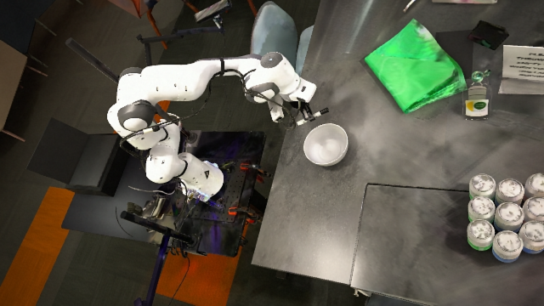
Question: Estimate the camera's range to the can at <505, 218>. Roughly is fine. Answer in a sentence.
Answer: The depth is 99 centimeters.

Question: In this photo, does the green cloth at <414, 51> lie less than 300 centimeters from the point the shot was taken from?
Answer: yep

Question: Is it point <237, 189> or point <130, 106> that's farther from the camera? Tell me briefly.
Answer: Point <237, 189>, by depth.

Question: Which of these is closer to the viewer: point <382, 283> or point <404, 48>? Answer in a sentence.
Answer: It's point <382, 283>.

Question: What's the camera depth reading for point <196, 70>? Roughly is fine. Tell me briefly.
Answer: Depth: 114 centimeters.

Question: Find the distance between point <466, 112> and the camera. Roughly is fine. Answer in a sentence.
Answer: It's roughly 124 centimeters from the lens.

Question: I want to know how far point <450, 287> is from the camera. Roughly is fine. Tell me briefly.
Answer: About 108 centimeters.

